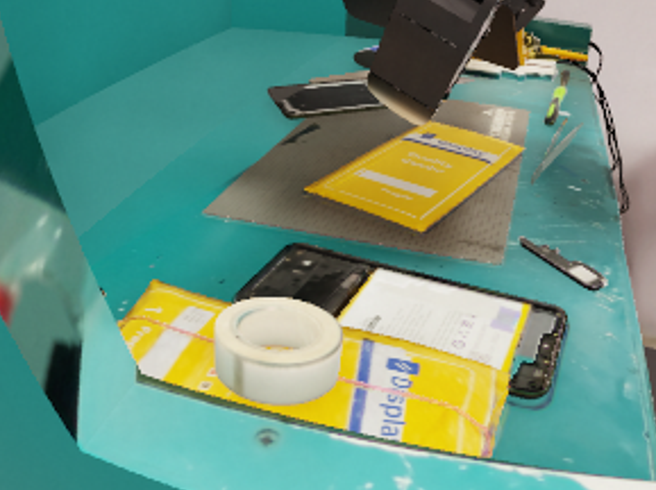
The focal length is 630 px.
### What's the z-distance of the white tape roll at column 289, row 320 from the camera in centimeters?
25.7

### Say whether the yellow packet at column 455, row 166 sits closer to the lens than the spot at pixel column 450, row 420 does. Reply YES or NO.
NO.

### Could you estimate how far the grey anti-slip mat at column 264, row 193 is from the camera in centimeters?
43.6

### Compare the depth of the spot at pixel column 262, row 327 and the spot at pixel column 359, row 3; which is closer to the camera?
spot at pixel column 262, row 327

